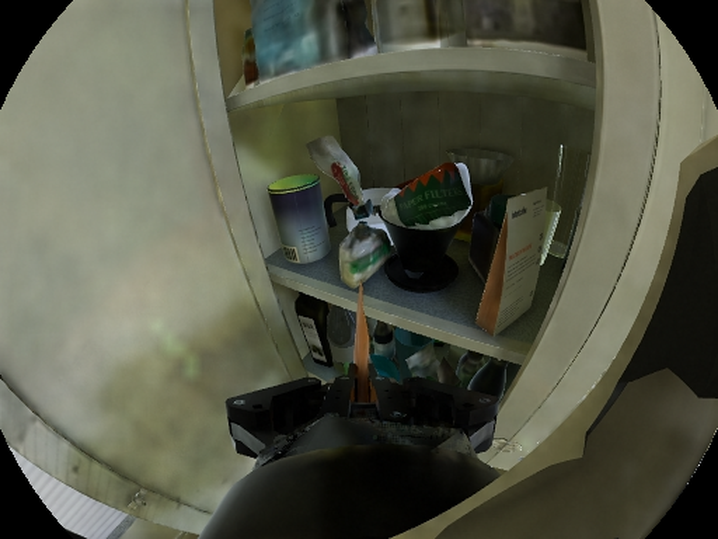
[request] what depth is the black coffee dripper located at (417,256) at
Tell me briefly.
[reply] It's roughly 36.0 cm from the lens.
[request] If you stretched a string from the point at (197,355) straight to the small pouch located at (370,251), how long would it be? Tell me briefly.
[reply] 26.7 cm
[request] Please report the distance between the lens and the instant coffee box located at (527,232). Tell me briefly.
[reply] Roughly 23.8 cm.
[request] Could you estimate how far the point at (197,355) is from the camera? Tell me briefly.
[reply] Roughly 27.9 cm.
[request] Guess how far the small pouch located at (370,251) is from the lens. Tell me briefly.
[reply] 37.0 cm from the camera.
